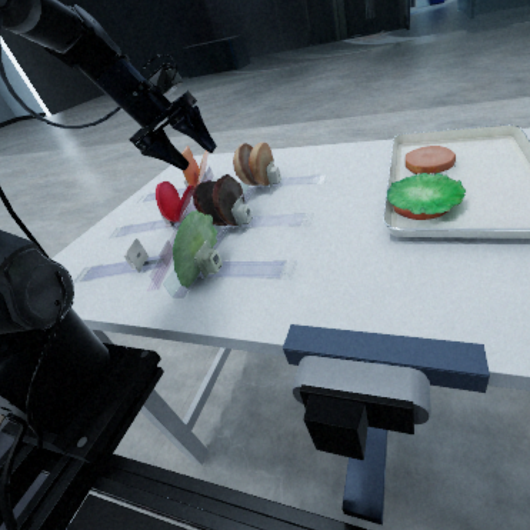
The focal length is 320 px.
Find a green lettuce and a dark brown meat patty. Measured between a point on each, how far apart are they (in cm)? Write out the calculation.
Green lettuce: at (413, 189), depth: about 54.1 cm
Dark brown meat patty: at (232, 187), depth: about 57.6 cm
Difference across the image: about 31.6 cm
Depth difference = 57.6 - 54.1 = 3.5 cm
Distance = sqrt(difference across the image^2 + depth difference^2) = sqrt(31.6^2 + 3.5^2) = 31.8 cm
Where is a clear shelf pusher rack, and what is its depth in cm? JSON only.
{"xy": [273, 270], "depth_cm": 47.3}
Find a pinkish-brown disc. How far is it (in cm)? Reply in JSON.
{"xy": [433, 155], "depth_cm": 63.9}
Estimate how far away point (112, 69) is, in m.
0.443
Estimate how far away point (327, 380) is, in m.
0.210
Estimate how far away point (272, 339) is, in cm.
38.1
